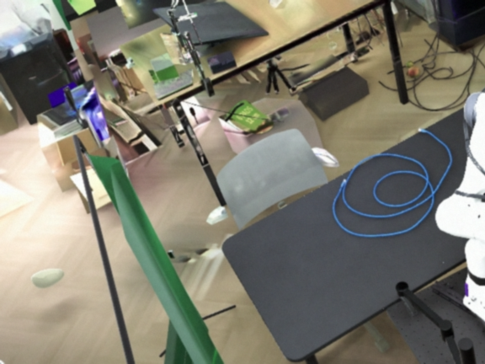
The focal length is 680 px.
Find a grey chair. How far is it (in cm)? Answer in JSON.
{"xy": [274, 168], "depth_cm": 307.5}
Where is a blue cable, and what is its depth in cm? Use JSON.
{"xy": [420, 130], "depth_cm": 292.3}
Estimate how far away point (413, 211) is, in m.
2.598
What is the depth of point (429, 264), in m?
2.392
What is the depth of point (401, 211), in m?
2.615
